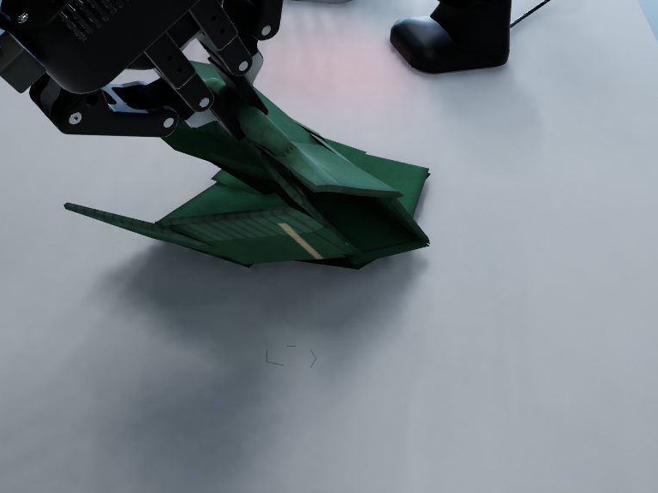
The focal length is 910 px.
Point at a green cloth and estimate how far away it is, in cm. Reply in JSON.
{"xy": [324, 185], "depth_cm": 44.1}
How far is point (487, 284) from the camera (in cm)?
59.9
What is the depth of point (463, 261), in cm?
61.5
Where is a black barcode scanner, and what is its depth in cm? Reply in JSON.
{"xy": [487, 44], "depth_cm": 82.2}
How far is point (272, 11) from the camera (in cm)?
40.6
